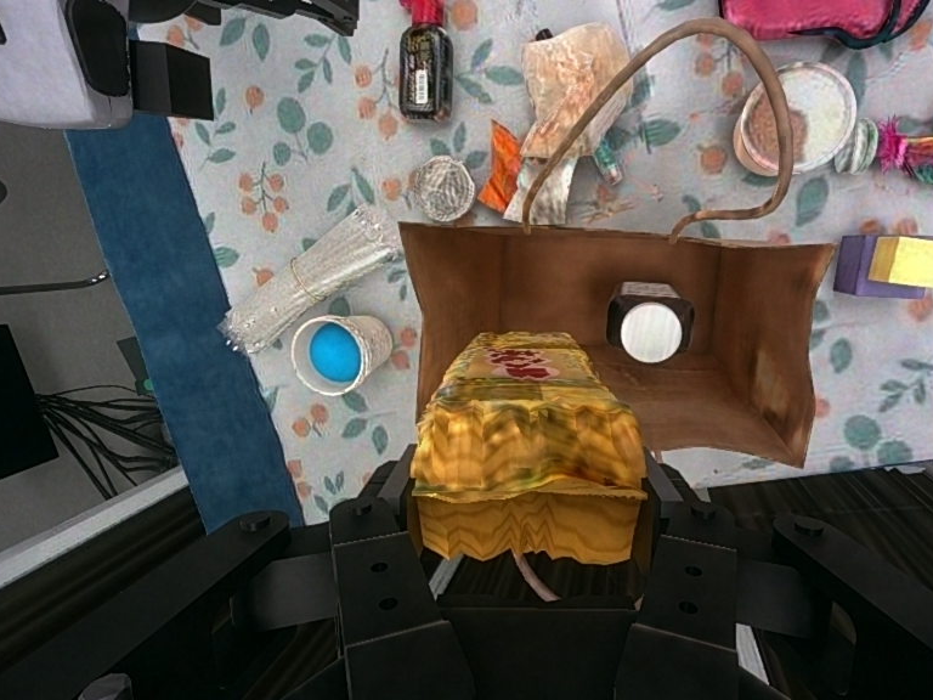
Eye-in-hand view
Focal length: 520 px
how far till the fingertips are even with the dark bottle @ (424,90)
36.4cm

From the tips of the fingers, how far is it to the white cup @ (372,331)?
39.6cm

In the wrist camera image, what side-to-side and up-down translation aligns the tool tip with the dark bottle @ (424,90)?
8.8cm to the left, 21.1cm up

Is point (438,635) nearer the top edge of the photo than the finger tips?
no

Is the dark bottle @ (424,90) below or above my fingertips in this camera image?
above

